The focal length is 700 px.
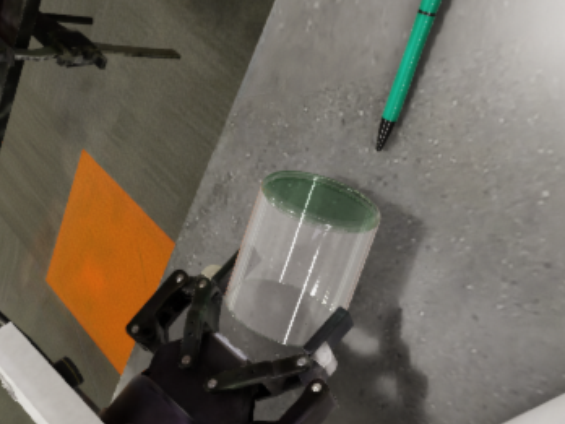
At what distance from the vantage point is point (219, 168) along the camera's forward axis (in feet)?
1.86

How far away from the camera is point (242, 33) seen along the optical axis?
1.81 meters

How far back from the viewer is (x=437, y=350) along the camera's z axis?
467 millimetres

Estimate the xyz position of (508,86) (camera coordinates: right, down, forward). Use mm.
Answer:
(125, -69, 414)

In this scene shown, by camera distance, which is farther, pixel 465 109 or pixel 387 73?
pixel 387 73

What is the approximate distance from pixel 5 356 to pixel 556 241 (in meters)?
0.32

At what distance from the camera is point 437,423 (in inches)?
18.70

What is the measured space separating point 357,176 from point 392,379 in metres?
0.14

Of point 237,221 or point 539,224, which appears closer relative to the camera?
point 539,224

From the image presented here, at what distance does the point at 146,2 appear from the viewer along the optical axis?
202.2 centimetres

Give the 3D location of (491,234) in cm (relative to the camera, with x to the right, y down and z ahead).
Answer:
(12.3, 1.4, 43.3)

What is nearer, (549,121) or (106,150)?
(549,121)

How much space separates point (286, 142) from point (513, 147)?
0.540 feet

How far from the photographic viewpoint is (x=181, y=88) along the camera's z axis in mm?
1988

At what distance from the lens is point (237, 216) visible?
0.56 meters

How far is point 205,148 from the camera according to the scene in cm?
196.4

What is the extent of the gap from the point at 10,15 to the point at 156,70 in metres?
1.38

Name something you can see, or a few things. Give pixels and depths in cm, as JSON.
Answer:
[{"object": "clear glass", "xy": [276, 291], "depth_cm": 43.1}]
